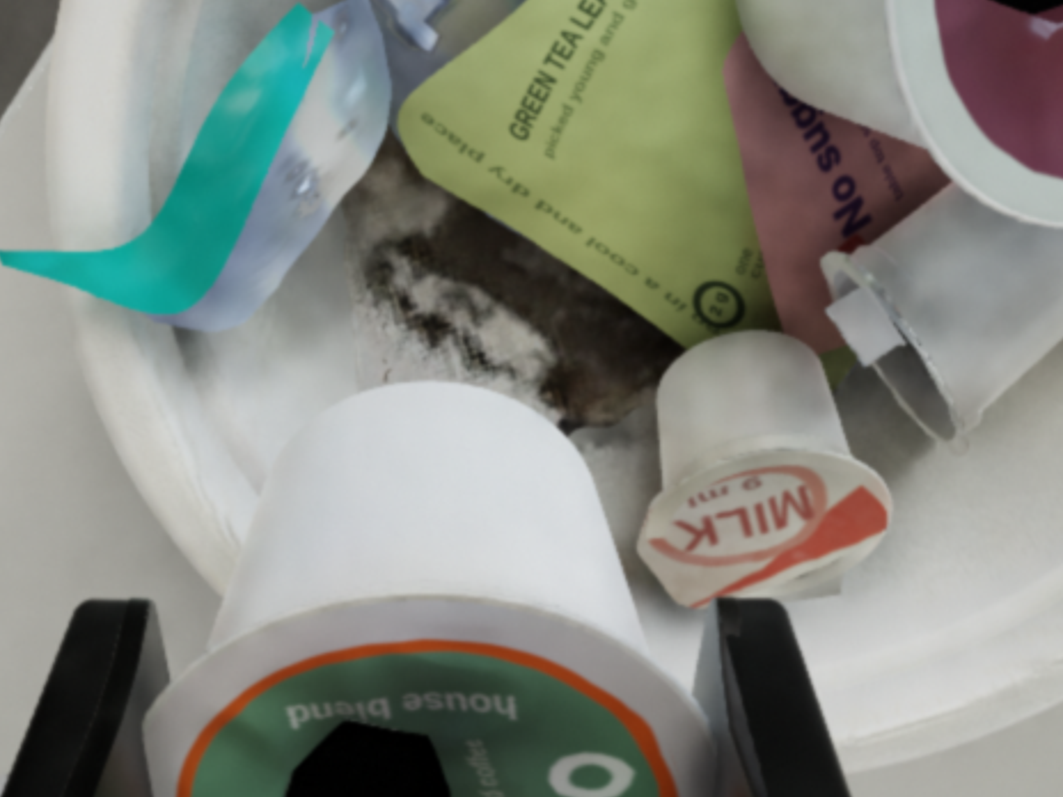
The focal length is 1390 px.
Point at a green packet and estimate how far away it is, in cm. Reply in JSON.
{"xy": [599, 12], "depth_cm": 15.6}
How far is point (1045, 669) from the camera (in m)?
0.181
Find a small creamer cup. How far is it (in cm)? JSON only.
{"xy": [777, 502], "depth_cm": 17.9}
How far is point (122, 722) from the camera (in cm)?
10.4
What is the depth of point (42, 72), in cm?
19.1
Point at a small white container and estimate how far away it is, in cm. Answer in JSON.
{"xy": [972, 287], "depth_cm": 16.6}
